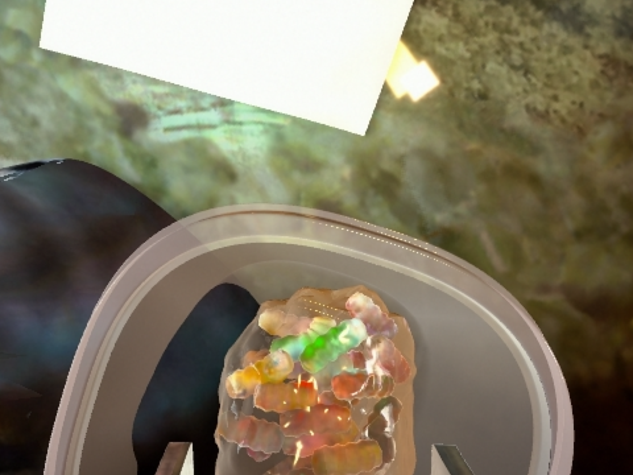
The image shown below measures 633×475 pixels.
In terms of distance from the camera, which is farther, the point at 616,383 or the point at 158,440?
the point at 616,383

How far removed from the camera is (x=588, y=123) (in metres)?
0.243

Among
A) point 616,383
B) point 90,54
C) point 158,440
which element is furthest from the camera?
point 616,383

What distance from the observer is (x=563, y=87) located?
0.242 metres

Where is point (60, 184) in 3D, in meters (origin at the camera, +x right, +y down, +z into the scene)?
(-0.115, -0.024, 0.219)

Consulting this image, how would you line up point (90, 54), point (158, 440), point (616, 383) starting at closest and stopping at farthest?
point (158, 440) → point (90, 54) → point (616, 383)

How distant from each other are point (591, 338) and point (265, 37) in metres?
0.214

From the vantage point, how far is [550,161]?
0.244m

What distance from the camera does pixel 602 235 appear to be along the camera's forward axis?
9.74 inches

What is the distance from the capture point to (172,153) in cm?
23.6

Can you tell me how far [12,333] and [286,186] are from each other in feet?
0.435

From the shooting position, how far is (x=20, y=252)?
0.201m

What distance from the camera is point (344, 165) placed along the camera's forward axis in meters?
0.240

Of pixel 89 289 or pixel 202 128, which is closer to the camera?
pixel 89 289

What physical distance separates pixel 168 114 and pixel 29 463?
0.520 ft

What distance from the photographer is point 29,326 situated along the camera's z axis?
19.6 centimetres

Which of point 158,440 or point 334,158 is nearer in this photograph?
point 158,440

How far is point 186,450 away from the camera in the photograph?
0.504 ft

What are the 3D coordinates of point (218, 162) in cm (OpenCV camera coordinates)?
(-4.7, -3.6, 23.7)

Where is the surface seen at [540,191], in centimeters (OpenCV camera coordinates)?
(10.7, -2.2, 24.5)

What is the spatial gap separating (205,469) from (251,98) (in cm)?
16.5

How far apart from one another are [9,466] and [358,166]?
0.190 m

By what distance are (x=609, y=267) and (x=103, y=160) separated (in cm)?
25.0
